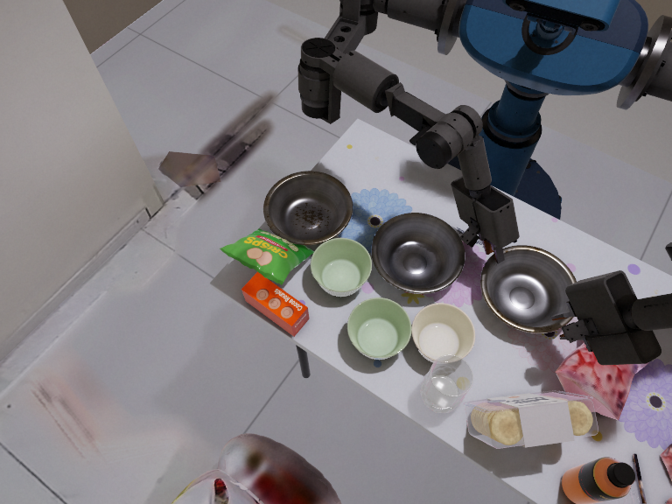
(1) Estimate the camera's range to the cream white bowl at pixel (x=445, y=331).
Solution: 101.2 centimeters
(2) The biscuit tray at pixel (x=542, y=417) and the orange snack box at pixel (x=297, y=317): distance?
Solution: 44.4 centimeters
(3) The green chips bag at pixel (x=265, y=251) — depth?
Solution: 97.4 centimeters
